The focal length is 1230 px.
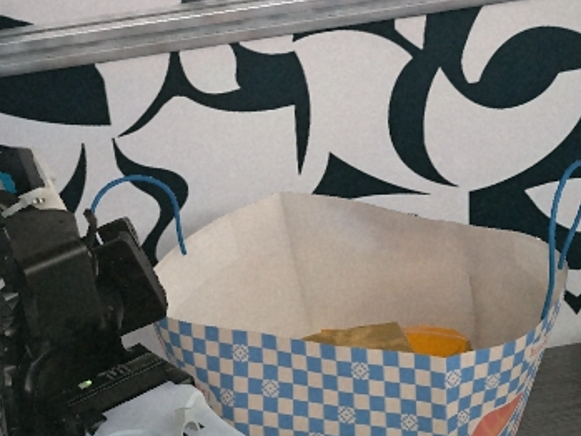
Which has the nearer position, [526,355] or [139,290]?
[139,290]

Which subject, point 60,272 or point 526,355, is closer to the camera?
point 60,272

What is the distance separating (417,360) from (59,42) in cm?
39.4

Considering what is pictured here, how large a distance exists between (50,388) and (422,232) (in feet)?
1.323

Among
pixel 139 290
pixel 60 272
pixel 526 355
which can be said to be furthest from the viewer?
pixel 526 355

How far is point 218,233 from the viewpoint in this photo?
101.7 cm

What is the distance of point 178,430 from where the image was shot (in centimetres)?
59.3

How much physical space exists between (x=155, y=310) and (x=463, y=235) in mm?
288

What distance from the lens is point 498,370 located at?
85.1cm

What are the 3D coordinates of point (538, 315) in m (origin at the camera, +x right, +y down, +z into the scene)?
(0.197, 0.077, 0.981)

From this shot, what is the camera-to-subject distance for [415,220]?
0.989 metres

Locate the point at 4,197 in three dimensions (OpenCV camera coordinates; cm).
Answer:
(-17.7, -1.3, 75.8)

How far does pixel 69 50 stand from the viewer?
100.4cm

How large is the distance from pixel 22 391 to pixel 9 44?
391 millimetres

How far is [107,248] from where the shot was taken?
800 mm

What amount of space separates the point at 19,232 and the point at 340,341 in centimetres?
33.0

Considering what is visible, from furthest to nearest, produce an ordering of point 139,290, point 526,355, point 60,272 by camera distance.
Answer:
point 526,355
point 139,290
point 60,272

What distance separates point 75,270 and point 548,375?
672 millimetres

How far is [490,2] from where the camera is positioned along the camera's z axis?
1.045 m

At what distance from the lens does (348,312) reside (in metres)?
1.116

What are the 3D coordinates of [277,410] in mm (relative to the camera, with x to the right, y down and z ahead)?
(-10, 138, 889)

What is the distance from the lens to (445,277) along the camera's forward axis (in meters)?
1.056
